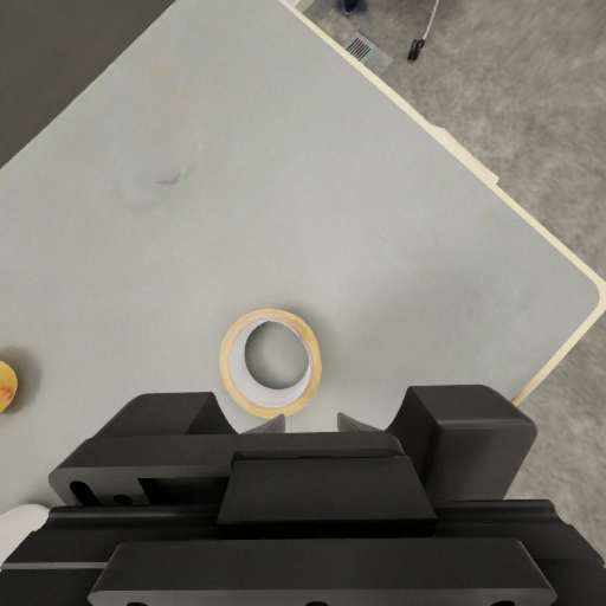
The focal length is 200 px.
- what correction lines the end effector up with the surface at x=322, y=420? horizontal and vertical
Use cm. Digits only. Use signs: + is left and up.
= -1.5, -6.5
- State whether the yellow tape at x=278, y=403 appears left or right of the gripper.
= left
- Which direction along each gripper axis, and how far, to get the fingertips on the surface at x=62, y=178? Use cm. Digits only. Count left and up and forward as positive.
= 30.2, 18.8, 17.1
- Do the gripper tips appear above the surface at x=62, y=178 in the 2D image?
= no
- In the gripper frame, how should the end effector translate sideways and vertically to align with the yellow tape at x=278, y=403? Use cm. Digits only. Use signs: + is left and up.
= 2.8, -2.1
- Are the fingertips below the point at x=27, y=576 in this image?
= no
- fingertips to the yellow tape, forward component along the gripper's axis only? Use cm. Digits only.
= 3.2
